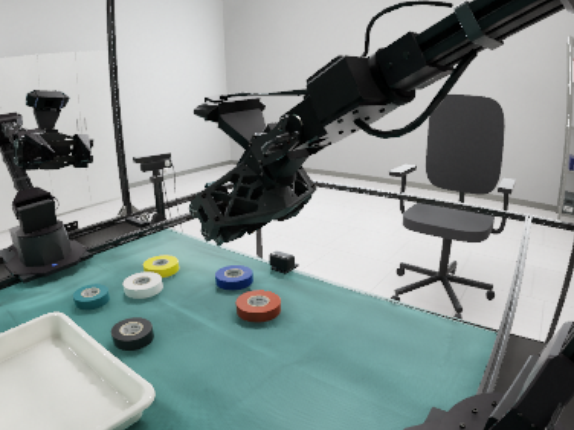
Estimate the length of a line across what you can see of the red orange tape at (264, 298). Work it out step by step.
True size ≈ 7.1 cm
Edges: (237, 305), (280, 305)
Size in the image = 280 - 237 = 43 px
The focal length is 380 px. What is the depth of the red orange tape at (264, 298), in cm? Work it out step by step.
Depth = focal length × true size / size in the image = 380 × 7.1 / 43 = 62.7 cm
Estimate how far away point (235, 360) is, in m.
0.511
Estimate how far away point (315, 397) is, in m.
0.433
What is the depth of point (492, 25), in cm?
17.0
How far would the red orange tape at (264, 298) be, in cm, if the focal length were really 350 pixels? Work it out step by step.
Depth = focal length × true size / size in the image = 350 × 7.1 / 43 = 57.8 cm
